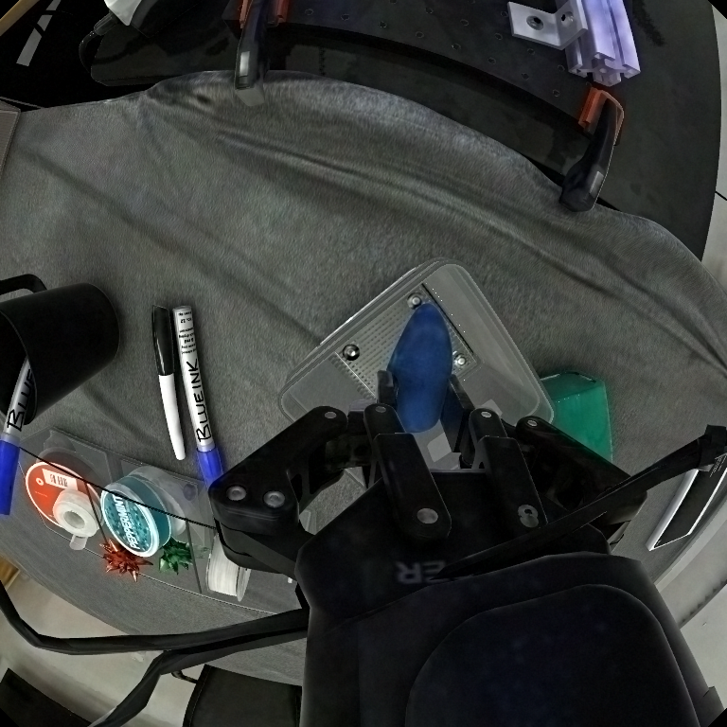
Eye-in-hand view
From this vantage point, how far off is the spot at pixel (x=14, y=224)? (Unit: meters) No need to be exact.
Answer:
It's roughly 0.20 m from the lens.
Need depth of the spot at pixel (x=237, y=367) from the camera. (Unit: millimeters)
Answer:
245 mm or so.
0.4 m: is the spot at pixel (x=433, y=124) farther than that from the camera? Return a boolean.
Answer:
False
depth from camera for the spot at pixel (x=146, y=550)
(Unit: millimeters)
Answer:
Approximately 242 mm.
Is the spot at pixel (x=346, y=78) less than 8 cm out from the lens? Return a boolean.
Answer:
False
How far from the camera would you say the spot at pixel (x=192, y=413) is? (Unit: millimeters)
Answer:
Close to 243 mm.
